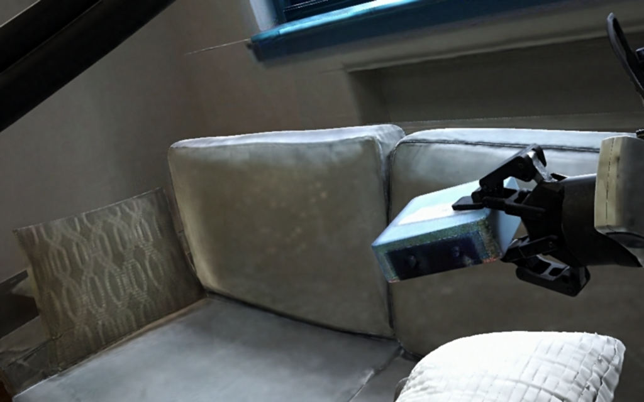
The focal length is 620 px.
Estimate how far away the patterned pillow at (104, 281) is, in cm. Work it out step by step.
True size ≈ 43.8 cm
Endpoints: (35, 301), (188, 257)
Size in pixels = √((188 − 35)² + (301 − 257)²) = 159 px
Depth = focal length × true size / size in pixels = 620 × 43.8 / 159 = 170.8 cm
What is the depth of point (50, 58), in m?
0.064
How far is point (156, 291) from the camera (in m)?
1.811
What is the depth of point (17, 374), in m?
1.728
